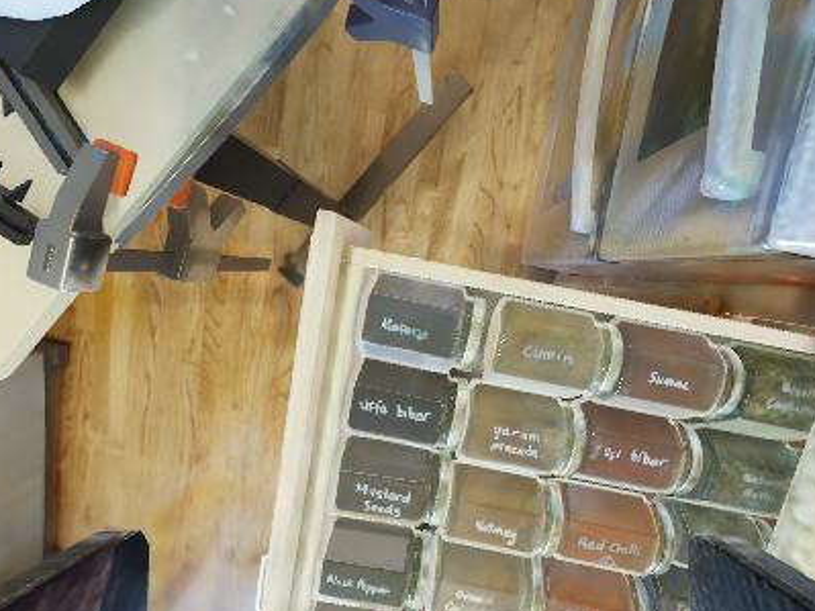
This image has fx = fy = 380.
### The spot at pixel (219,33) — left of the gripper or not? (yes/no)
yes

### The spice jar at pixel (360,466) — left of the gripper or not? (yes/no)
yes

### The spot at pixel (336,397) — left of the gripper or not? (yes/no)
yes

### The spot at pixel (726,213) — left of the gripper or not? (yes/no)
no

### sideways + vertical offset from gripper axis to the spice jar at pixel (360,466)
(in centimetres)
6.2 cm left; 6.1 cm down

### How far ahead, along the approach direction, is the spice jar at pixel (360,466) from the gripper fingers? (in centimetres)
26.6 cm

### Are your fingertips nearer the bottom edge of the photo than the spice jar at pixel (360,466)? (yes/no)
yes

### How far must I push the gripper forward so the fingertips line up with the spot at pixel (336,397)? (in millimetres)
239 mm

